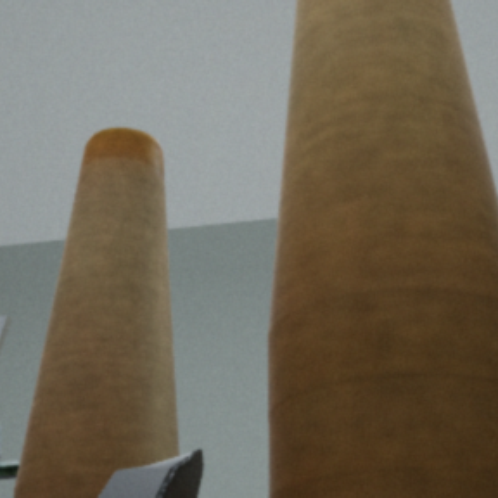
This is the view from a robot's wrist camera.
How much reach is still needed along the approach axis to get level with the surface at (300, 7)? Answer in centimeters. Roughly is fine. 8cm
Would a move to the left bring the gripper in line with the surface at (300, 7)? yes
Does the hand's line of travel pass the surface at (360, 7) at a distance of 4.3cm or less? no
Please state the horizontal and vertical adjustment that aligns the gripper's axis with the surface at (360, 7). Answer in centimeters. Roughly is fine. 1cm left, 11cm up
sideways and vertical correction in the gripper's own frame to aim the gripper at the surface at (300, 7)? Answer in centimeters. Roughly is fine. 3cm left, 11cm up
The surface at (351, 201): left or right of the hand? left
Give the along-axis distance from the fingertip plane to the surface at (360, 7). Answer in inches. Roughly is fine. 2in
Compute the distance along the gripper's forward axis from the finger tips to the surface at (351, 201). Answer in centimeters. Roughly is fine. 2cm
